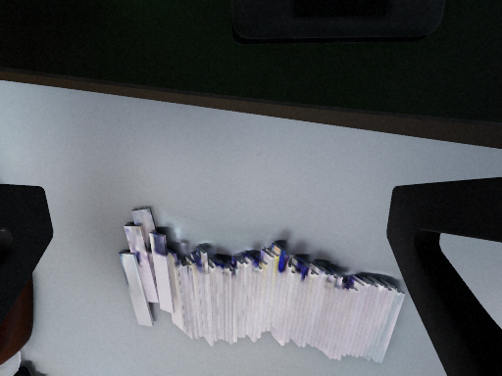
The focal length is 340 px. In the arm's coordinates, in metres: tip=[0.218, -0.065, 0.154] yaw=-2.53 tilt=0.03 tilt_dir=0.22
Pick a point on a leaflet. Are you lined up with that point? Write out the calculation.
Leaflet: pixel (190, 314)
Going straight down, the gripper lands at: (246, 116)
Error right in the picture: about -0.053 m
Error up in the picture: about -0.186 m
Picture right, in the arm's axes = (cos(yaw), sin(yaw)) = (cos(-2.53), sin(-2.53)) = (-0.819, -0.574)
Picture up, in the arm's axes = (-sin(yaw), cos(yaw)) = (0.574, -0.819)
Move = error right * picture right + error up * picture up = -0.053 * (-0.819, -0.574) + (-0.186) * (0.574, -0.819) = (-0.063, 0.183) m
Target = tip + move = (0.218, -0.065) + (-0.063, 0.183) = (0.155, 0.118) m
Length of the move = sqrt((-0.063)^2 + 0.183^2) = 0.194 m
Lined up (within 0.02 m)? 0.194 >= 0.02, so no
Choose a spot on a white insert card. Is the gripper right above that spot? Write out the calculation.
White insert card: pixel (136, 283)
Going straight down, the gripper lands at: (246, 116)
Error right in the picture: about -0.105 m
Error up in the picture: about -0.156 m
Picture right, in the arm's axes = (cos(yaw), sin(yaw)) = (cos(-2.53), sin(-2.53)) = (-0.819, -0.574)
Picture up, in the arm's axes = (-sin(yaw), cos(yaw)) = (0.574, -0.819)
Move = error right * picture right + error up * picture up = -0.105 * (-0.819, -0.574) + (-0.156) * (0.574, -0.819) = (-0.004, 0.188) m
Target = tip + move = (0.218, -0.065) + (-0.004, 0.188) = (0.214, 0.123) m
Length of the move = sqrt((-0.004)^2 + 0.188^2) = 0.188 m
Lined up (within 0.02 m)? 0.188 >= 0.02, so no
